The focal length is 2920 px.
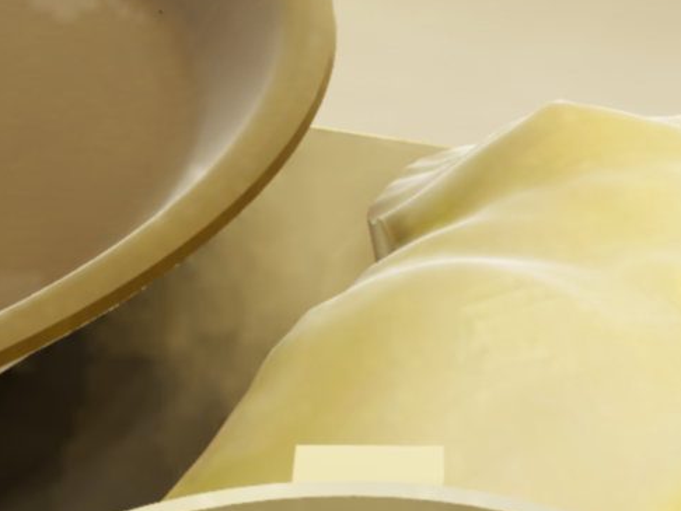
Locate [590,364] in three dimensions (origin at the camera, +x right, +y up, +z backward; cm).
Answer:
(3.7, -1.6, -43.7)

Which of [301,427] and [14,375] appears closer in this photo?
[301,427]

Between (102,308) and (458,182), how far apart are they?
0.093m

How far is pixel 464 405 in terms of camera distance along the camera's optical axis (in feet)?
1.401

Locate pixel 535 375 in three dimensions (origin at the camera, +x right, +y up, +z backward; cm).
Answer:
(2.9, -1.8, -43.3)

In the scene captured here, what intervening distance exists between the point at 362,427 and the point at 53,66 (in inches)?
5.92

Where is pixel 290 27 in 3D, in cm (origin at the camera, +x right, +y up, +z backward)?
(-0.9, 4.1, -52.1)

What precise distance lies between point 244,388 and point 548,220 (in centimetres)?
6.3

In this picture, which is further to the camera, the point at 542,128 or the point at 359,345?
the point at 542,128

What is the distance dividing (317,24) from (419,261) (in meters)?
0.063

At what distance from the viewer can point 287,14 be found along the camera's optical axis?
527mm

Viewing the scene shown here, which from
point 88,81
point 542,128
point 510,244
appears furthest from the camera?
point 88,81

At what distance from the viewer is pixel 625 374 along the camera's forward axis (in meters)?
0.436

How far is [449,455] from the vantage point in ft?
1.380

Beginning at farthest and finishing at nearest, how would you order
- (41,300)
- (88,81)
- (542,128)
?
(88,81), (542,128), (41,300)

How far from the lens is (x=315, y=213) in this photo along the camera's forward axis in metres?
0.568

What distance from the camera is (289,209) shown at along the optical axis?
570mm

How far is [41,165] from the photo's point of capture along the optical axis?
0.519 m

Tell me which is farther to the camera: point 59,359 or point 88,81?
point 88,81

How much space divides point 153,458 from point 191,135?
0.233 ft

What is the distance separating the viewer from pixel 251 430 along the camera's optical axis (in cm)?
44.8

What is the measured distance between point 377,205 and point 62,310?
122 mm

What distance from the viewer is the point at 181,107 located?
54.0 cm
